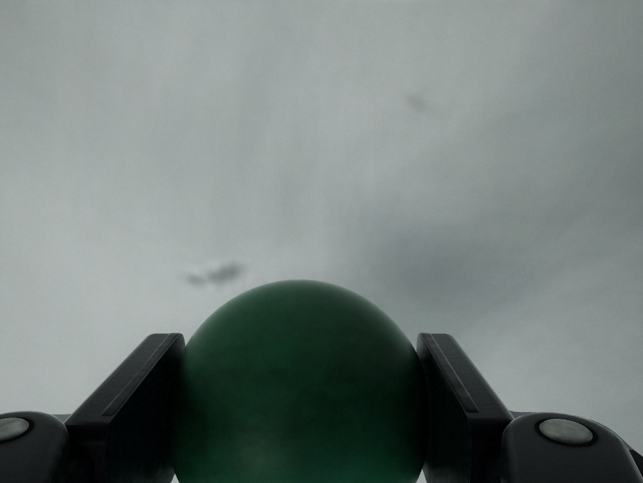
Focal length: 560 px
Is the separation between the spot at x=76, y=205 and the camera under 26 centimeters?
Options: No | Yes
Yes
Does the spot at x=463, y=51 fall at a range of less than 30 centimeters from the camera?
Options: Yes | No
Yes
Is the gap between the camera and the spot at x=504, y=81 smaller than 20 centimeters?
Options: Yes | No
Yes
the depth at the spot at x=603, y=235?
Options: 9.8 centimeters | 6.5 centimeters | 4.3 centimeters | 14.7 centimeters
14.7 centimeters
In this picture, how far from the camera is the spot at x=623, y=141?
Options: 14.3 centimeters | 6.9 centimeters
14.3 centimeters
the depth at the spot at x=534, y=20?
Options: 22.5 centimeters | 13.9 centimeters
13.9 centimeters
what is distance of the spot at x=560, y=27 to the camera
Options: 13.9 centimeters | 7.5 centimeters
13.9 centimeters
